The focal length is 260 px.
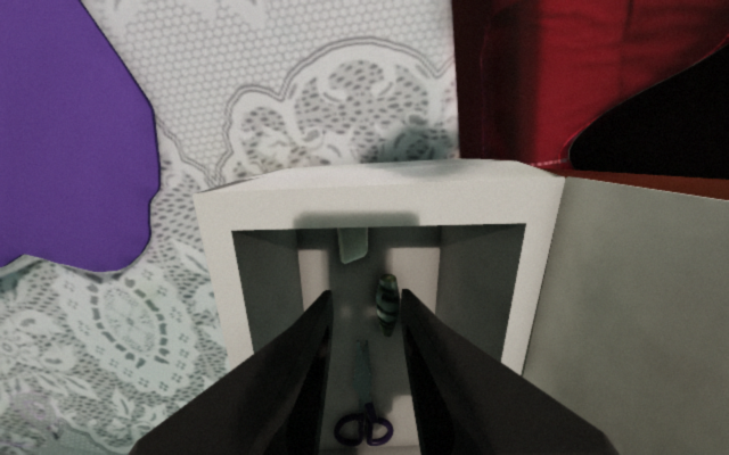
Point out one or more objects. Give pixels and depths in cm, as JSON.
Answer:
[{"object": "purple handled scissors", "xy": [365, 382], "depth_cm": 22.3}]

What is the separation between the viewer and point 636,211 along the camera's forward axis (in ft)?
0.226

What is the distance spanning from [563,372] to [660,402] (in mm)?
29

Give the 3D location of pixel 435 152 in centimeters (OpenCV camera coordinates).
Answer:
(4.9, -5.1, 17.7)

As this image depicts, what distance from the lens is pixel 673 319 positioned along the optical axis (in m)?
0.063

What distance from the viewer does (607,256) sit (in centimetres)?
7.7

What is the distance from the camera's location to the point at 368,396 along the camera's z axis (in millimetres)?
228

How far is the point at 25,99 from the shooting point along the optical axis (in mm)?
150

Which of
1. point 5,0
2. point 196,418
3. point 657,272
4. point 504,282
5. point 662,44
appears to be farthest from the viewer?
point 662,44

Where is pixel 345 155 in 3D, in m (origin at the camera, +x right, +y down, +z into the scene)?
(-0.013, -0.049, 0.175)

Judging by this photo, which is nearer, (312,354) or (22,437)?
(312,354)

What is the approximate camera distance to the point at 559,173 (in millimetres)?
142

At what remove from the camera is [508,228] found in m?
0.103

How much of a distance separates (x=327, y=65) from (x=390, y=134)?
5.6cm

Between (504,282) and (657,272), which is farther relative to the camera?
(504,282)

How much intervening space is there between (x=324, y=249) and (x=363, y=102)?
10.3 cm

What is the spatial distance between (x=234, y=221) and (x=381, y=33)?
0.142 meters

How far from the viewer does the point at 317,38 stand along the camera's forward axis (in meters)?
0.154
